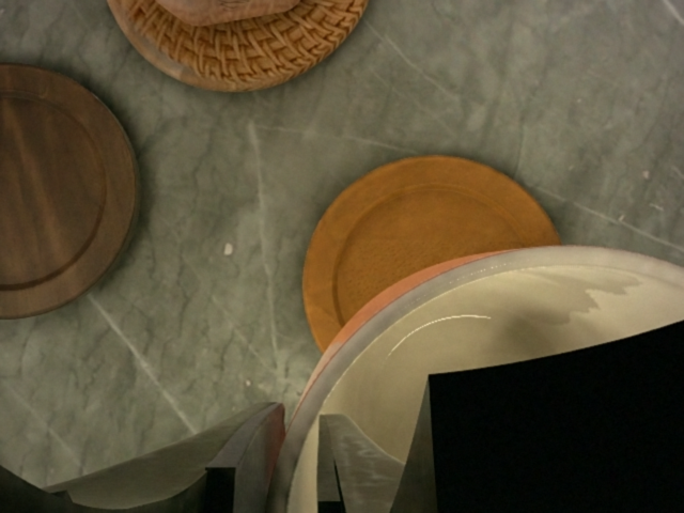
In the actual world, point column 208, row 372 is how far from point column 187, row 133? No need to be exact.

Estimated: 9 centimeters.

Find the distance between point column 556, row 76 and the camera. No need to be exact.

26 centimeters from the camera.

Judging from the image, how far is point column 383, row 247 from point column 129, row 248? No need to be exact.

approx 9 centimeters

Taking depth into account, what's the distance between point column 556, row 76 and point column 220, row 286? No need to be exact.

Roughly 14 centimeters in a straight line.

